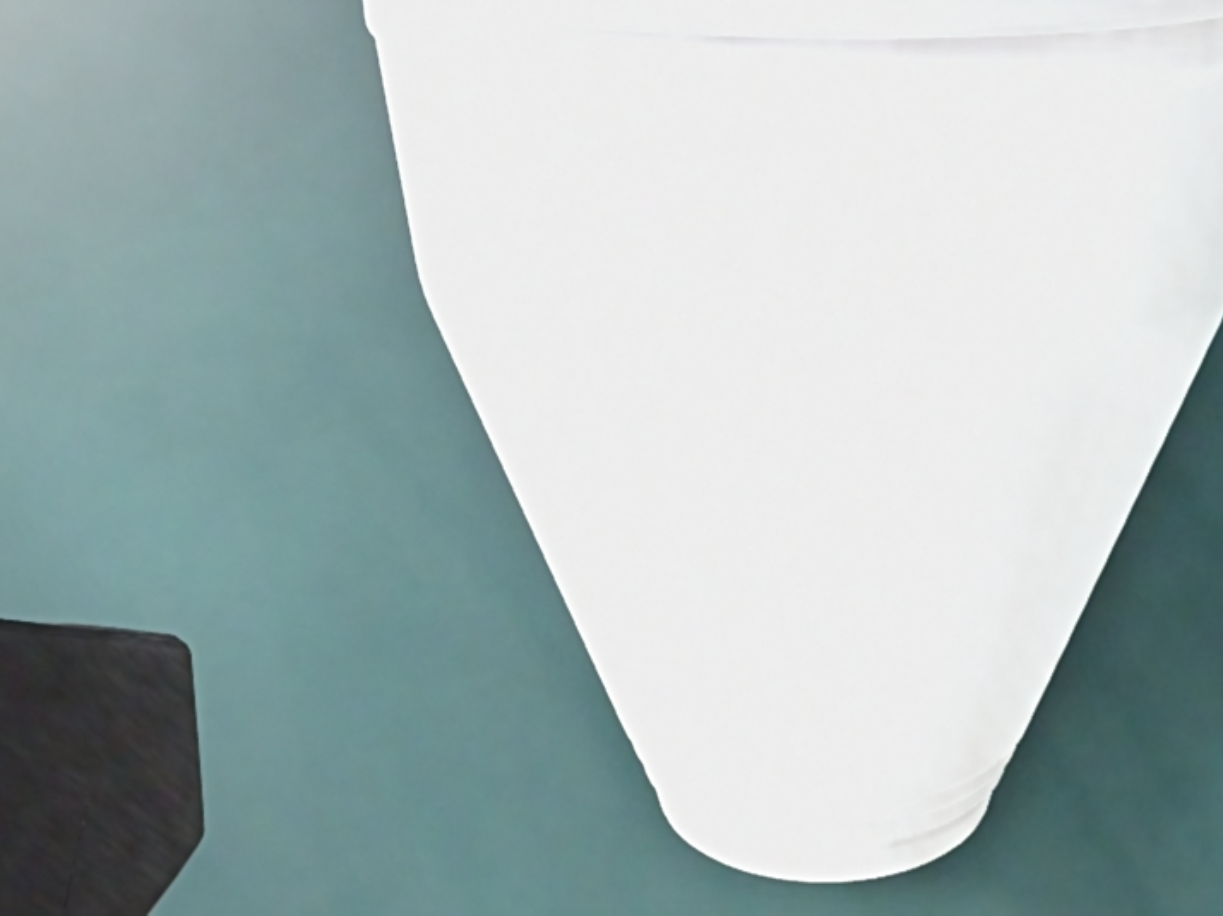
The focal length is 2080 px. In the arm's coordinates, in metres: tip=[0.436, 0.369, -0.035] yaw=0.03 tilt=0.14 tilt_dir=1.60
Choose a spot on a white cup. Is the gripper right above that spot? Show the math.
White cup: pixel (778, 322)
Spot straight below the gripper: (825, 591)
Error right in the image ≈ -0.003 m
Error up in the image ≈ 0.020 m
Image right, in the arm's axes = (cos(yaw), sin(yaw)) = (cos(0.03), sin(0.03)) = (1.000, 0.030)
Image up, in the arm's axes = (-sin(yaw), cos(yaw)) = (-0.030, 1.000)
Move = error right · image right + error up · image up = -0.003 · (1.000, 0.030) + 0.020 · (-0.030, 1.000) = (-0.004, 0.020) m
New position = tip + move = (0.436, 0.369) + (-0.004, 0.020) = (0.432, 0.389) m
Length of the move = √((-0.004)² + 0.020²) = 0.02040 m
Lined up (within 0.02 m)? 0.02040 ≥ 0.02, so no
